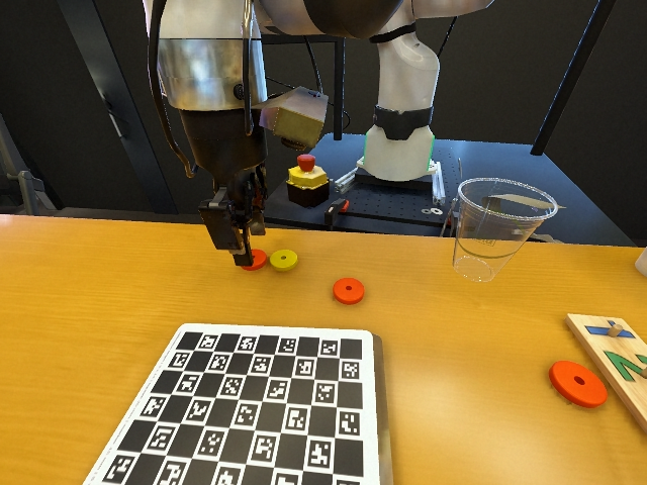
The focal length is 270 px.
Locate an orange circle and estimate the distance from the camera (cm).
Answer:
(572,382), 22.9 cm

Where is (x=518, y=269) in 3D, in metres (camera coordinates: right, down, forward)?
(0.260, 0.036, 0.356)

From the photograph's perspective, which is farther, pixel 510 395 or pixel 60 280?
pixel 60 280

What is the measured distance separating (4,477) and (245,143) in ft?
1.017

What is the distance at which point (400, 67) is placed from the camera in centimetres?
48.1

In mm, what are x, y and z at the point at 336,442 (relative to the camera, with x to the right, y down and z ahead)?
(9, 142, 190)

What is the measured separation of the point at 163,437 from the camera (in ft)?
0.660

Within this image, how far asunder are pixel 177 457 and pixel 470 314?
0.299 m

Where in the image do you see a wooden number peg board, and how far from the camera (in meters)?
(618, 356), 0.246 meters

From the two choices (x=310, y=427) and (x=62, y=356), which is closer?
(x=310, y=427)

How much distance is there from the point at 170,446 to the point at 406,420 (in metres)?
0.182

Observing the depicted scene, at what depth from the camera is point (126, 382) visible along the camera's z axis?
0.244 metres

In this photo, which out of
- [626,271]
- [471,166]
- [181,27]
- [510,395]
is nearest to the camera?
[181,27]

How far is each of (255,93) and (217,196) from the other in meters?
0.099

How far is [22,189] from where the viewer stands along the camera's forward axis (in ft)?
2.270

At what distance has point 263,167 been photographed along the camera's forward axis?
354mm

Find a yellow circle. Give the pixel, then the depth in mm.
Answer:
(289, 257), 367 mm

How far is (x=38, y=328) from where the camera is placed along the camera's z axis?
292 mm

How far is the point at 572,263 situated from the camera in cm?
36.4

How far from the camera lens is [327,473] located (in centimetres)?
17.6

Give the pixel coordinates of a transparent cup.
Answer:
(517,205)
